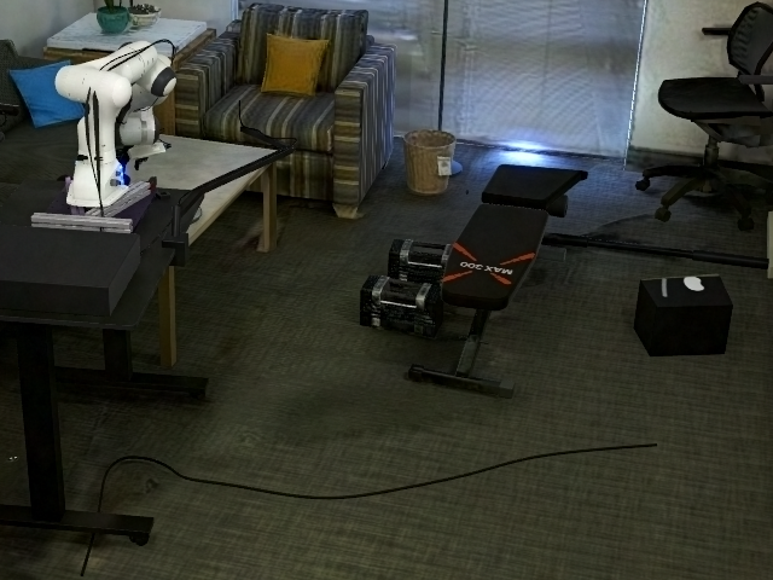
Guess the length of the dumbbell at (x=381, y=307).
approx. 0.32 m

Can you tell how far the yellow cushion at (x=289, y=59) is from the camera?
approx. 6.32 m

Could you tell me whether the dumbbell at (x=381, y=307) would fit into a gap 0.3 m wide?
yes

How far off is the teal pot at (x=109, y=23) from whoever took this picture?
approx. 6.28 m

